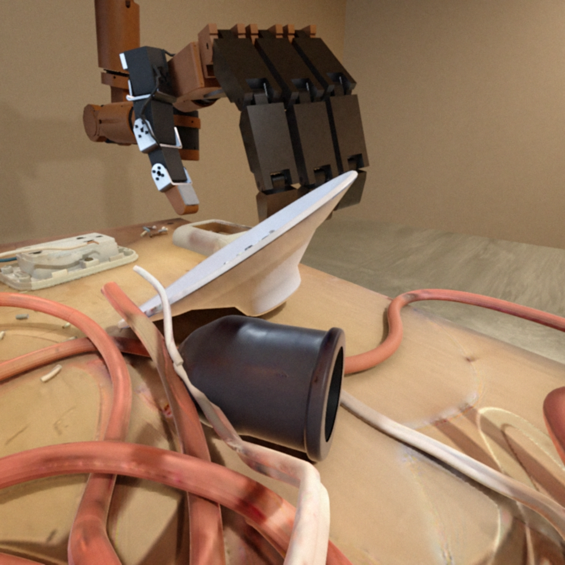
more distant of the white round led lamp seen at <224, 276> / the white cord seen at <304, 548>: the white round led lamp
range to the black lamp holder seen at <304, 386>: 9 cm
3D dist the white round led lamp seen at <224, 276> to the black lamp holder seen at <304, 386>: 5 cm
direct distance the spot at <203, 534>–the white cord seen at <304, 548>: 4 cm
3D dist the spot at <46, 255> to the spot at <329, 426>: 25 cm
